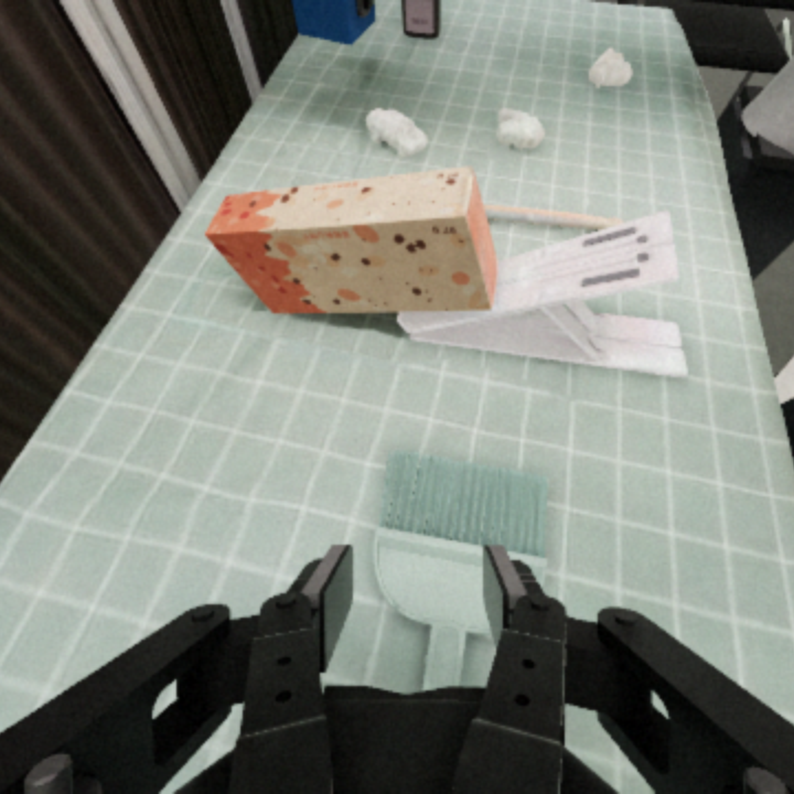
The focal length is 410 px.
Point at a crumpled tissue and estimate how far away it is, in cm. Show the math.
Pixel: (413, 140)
Opposite edges: (366, 117), (425, 146)
Size in pixels = √((425 − 366)² + (146 − 117)²) = 66 px
Real size ≈ 8.4 cm
Depth = focal length × real size / size in pixels = 410 × 8.4 / 66 = 52.2 cm
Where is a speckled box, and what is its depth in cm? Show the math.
Pixel: (290, 259)
Opposite edges: (231, 265), (491, 236)
Size in pixels = √((491 − 231)² + (265 − 236)²) = 262 px
Real size ≈ 21.2 cm
Depth = focal length × real size / size in pixels = 410 × 21.2 / 262 = 33.2 cm
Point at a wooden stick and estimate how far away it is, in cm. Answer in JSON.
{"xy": [581, 221], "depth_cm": 44.3}
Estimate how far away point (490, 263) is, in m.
0.320
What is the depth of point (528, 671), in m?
0.072
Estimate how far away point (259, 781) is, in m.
0.049
